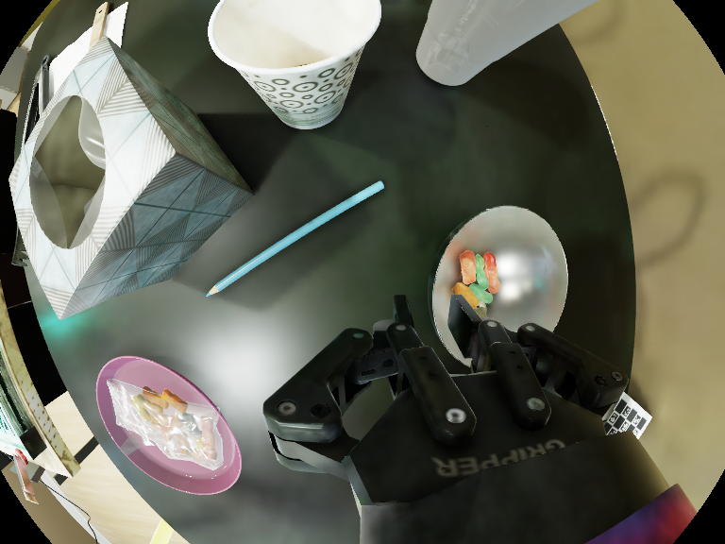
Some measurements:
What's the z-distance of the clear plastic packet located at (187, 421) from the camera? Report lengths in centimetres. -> About 20.7 cm from the camera.
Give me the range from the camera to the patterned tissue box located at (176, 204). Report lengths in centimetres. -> It's roughly 11.9 cm from the lens.
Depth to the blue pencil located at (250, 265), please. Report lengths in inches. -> Looks like 8.4 in.
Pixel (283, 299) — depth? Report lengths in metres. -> It's roughly 0.228 m from the lens.
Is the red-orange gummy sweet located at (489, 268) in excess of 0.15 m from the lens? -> yes
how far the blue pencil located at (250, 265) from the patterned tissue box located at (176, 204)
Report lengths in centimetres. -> The distance is about 10.0 cm.
